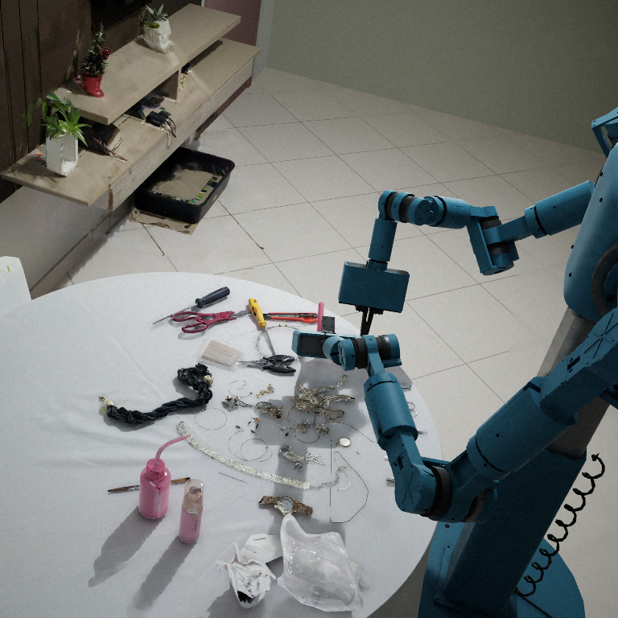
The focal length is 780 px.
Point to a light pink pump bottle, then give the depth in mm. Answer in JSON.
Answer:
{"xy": [188, 521], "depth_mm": 1276}

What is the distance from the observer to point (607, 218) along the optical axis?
3.936 ft

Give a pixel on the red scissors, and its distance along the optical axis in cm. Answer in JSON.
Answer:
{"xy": [233, 315], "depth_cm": 180.6}

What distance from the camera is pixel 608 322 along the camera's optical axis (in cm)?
100.3

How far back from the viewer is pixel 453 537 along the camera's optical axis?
79.99 inches

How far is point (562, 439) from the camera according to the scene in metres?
1.518

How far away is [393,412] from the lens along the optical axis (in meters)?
1.268

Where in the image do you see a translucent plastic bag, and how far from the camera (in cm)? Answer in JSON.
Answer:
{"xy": [328, 566], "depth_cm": 125.5}

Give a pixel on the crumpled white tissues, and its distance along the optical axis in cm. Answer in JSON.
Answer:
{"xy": [248, 578], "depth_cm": 119.8}

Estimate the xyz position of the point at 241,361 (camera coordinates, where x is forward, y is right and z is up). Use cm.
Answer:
(168.1, -14.4, -11.3)

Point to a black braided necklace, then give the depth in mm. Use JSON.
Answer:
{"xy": [128, 418], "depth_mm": 1491}

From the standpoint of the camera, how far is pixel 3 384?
5.025 feet

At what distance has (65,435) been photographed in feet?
4.772

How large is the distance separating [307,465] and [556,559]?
2.981 ft

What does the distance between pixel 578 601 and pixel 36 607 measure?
134.3 cm

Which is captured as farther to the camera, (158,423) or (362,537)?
(158,423)

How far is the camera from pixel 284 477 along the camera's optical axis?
145.5cm

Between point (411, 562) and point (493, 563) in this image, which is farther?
point (493, 563)

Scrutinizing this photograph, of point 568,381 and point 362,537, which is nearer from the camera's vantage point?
point 568,381

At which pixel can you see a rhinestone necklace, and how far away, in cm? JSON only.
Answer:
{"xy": [198, 446], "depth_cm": 148.2}

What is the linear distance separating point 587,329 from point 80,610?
3.118ft

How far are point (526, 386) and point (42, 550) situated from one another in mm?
801

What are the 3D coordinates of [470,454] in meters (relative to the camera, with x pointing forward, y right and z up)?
(1.143, 0.235, -0.212)
